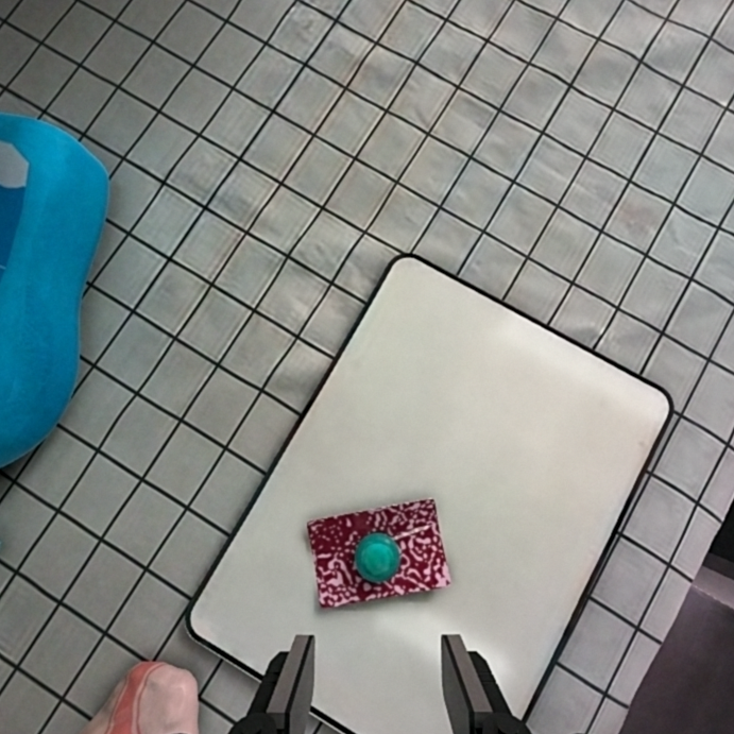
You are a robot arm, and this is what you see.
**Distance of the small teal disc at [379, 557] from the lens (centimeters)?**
approximately 21.4 centimetres

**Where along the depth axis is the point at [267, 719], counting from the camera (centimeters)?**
approximately 8.9 centimetres

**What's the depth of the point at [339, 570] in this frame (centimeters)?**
approximately 22.5 centimetres

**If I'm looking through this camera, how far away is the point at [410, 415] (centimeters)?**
approximately 23.9 centimetres

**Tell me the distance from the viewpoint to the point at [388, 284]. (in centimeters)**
approximately 25.2 centimetres

